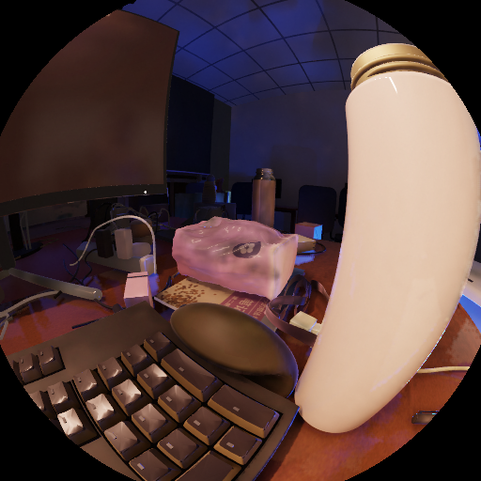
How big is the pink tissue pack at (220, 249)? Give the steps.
True size ≈ 15.2 cm
Endpoints: (173, 237), (293, 268)
Size in pixels = √((293 − 173)² + (268 − 237)²) = 124 px
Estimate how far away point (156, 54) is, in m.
0.185
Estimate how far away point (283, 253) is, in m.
0.177
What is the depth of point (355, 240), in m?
0.055
